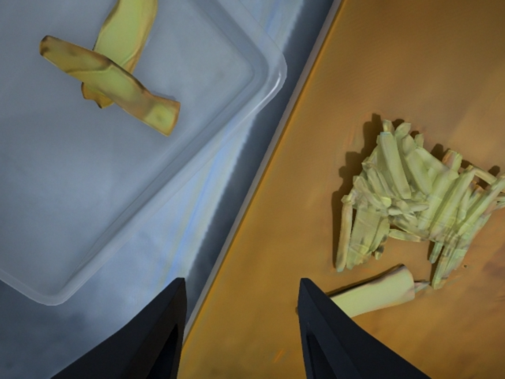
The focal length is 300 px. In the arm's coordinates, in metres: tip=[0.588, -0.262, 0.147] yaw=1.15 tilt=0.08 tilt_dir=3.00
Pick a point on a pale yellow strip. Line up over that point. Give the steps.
Pale yellow strip: at (398, 181)
Where the gripper would land: (246, 188)
Error right in the image ≈ 0.081 m
Error up in the image ≈ 0.021 m
Image right, in the arm's axes = (cos(yaw), sin(yaw)) = (cos(1.15), sin(1.15)) = (0.408, 0.913)
Image up, in the arm's axes = (-sin(yaw), cos(yaw)) = (-0.913, 0.408)
Move = error right × image right + error up × image up = 0.081 × (0.408, 0.913) + 0.021 × (-0.913, 0.408) = (0.014, 0.083) m
Goal = tip + move = (0.588, -0.262) + (0.014, 0.083) = (0.602, -0.179) m
Length of the move = √(0.014² + 0.083²) = 0.084 m
Lined up already (within 0.02 m)? 0.084 ≥ 0.02, so no
